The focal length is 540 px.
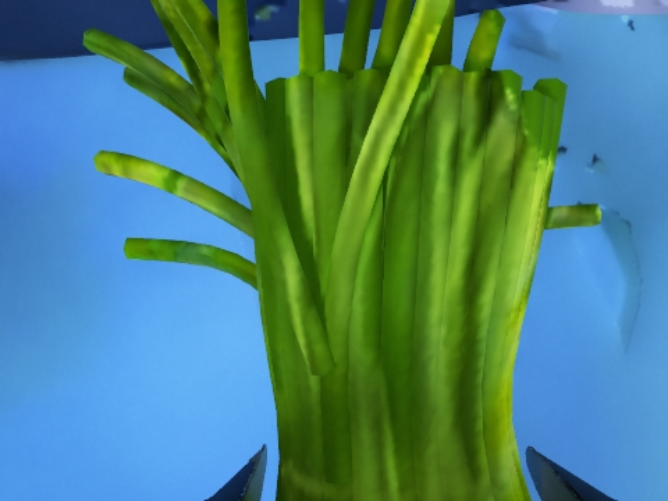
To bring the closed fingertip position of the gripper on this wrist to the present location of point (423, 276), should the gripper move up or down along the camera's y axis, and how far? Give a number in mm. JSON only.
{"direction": "up", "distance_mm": 45}

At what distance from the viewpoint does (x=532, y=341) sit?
0.25 metres

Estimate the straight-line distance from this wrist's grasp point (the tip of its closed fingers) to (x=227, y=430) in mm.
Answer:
136

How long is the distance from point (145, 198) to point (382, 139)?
0.19m

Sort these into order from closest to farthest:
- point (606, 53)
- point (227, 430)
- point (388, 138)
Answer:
1. point (388, 138)
2. point (227, 430)
3. point (606, 53)

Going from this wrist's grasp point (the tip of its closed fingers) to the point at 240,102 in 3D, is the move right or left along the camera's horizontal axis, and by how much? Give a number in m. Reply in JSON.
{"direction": "left", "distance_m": 0.035}

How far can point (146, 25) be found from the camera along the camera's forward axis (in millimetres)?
266

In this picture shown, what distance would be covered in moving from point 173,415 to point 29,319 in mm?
82

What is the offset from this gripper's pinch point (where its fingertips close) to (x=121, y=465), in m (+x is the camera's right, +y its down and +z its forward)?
(-0.113, 0.048, 0.114)

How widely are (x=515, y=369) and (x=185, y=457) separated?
15.8 cm

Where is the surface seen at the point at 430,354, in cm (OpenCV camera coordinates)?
(2.0, 2.1, 11.1)

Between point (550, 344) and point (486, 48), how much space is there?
0.560 feet

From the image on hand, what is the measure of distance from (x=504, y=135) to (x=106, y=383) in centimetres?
21.7

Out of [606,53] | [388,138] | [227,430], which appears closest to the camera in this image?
[388,138]

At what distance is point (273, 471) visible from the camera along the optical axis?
0.25m

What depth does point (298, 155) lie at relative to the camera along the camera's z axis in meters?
0.12

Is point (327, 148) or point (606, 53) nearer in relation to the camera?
point (327, 148)

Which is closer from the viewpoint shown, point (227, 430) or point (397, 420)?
point (397, 420)

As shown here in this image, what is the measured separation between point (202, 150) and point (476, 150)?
0.18 m

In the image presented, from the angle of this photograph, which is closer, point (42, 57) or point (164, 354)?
point (164, 354)

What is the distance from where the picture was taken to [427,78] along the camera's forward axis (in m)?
0.12

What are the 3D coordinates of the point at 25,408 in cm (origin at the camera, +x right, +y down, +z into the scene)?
(-14.3, 7.3, 25.4)

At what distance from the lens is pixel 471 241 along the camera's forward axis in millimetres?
114

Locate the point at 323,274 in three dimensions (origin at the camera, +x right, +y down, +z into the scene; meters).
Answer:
(-0.002, 0.005, 0.115)

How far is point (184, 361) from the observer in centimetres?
25.6

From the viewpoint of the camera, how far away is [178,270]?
262 mm

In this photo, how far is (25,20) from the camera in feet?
0.85
